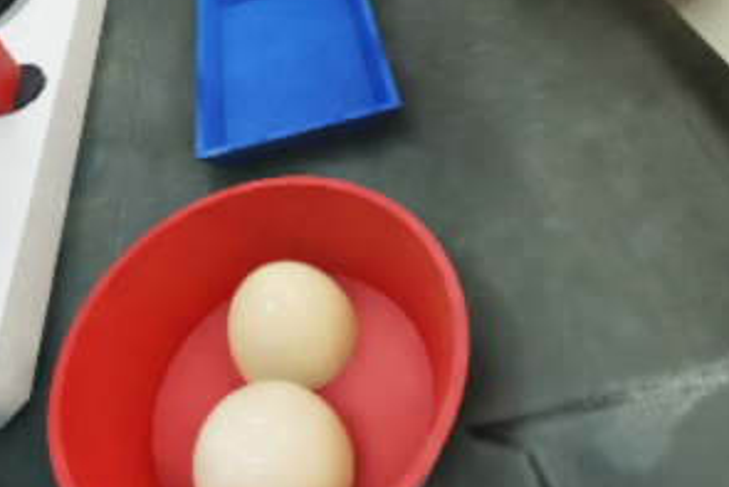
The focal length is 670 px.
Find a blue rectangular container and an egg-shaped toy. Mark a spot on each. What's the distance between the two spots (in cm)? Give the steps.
Blue rectangular container: at (255, 55), depth: about 32.2 cm
Egg-shaped toy: at (268, 332), depth: about 19.1 cm
Difference across the image: about 10.1 cm
Depth difference = 32.2 - 19.1 = 13.1 cm
Straight-line distance = sqrt(difference across the image^2 + depth difference^2) = sqrt(10.1^2 + 13.1^2) = 16.5 cm
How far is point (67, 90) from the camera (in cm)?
31.2
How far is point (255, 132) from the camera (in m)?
0.285
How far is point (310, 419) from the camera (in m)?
0.170
